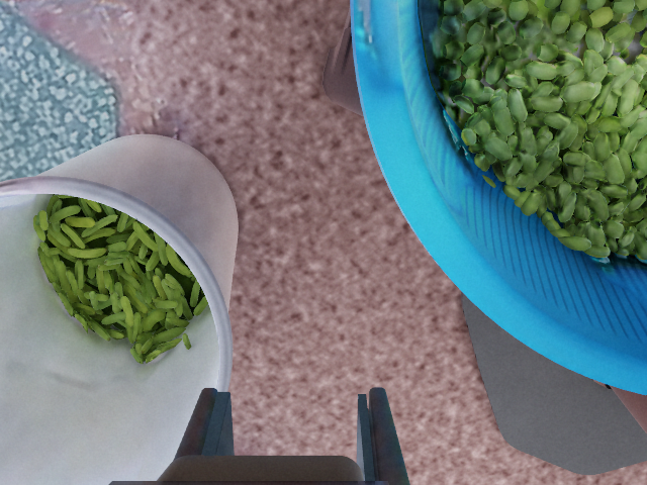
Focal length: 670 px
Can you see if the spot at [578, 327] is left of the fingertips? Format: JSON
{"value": false}
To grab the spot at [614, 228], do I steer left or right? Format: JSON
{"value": "right"}
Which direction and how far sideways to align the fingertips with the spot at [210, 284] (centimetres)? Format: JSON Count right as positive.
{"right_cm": -8.7}
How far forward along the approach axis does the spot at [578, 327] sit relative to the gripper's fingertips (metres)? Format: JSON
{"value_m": 0.178}
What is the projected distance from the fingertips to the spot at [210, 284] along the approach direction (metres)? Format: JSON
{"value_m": 0.375}
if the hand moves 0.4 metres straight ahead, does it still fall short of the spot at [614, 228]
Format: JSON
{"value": false}
